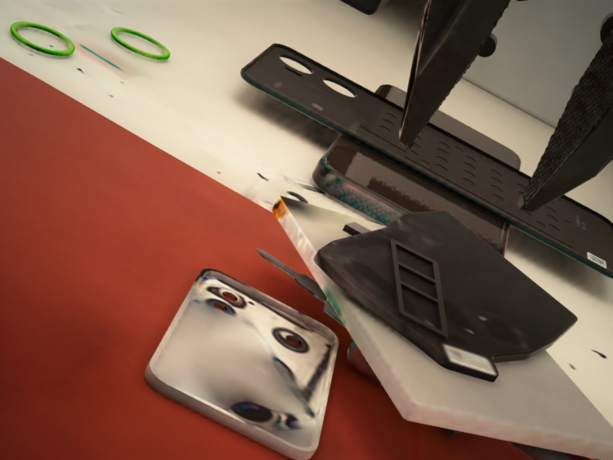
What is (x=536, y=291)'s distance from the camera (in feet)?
1.092

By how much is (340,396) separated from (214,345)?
1.30 inches

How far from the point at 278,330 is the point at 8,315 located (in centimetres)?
7.3

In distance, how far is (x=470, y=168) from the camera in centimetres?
48.9

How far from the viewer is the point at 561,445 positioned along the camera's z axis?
27.3 cm

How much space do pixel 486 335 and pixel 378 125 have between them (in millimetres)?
200

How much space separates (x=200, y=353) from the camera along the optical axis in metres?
0.272

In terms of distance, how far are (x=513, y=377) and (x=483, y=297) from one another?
0.030m

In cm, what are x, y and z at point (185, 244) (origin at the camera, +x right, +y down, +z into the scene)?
(-3.2, 0.4, 32.1)

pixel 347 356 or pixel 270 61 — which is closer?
pixel 347 356

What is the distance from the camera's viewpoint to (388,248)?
30.8 cm

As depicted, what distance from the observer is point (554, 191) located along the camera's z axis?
0.275m

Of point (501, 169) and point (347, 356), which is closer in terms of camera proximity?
point (347, 356)

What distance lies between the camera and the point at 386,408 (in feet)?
0.962

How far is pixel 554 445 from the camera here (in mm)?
273

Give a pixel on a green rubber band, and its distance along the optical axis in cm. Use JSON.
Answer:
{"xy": [12, 32], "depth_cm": 40.7}

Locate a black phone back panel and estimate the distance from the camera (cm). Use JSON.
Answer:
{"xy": [558, 230], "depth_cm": 47.1}

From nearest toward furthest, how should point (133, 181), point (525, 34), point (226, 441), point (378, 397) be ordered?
point (226, 441) < point (378, 397) < point (133, 181) < point (525, 34)

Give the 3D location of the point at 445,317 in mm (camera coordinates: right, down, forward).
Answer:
(33, 21, 287)

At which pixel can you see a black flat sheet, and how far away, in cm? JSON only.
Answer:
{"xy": [475, 317], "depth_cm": 29.9}
